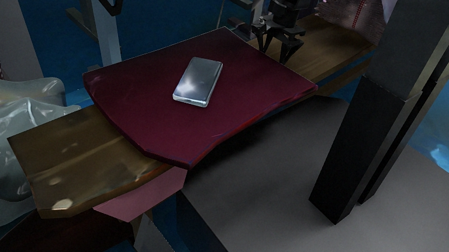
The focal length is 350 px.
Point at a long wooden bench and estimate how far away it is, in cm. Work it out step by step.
Location: (65, 165)
Edge pixels: (7, 139), (170, 197)
Apparent span = √((170 − 7)² + (197 − 139)²) = 173 px
True span ≈ 32.0 cm
Depth = focal length × true span / apparent span = 350 × 32.0 / 173 = 64.7 cm
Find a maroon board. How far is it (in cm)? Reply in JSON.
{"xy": [144, 87], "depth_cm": 76.0}
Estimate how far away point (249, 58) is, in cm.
87.7
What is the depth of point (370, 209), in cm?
80.7
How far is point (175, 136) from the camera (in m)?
0.662
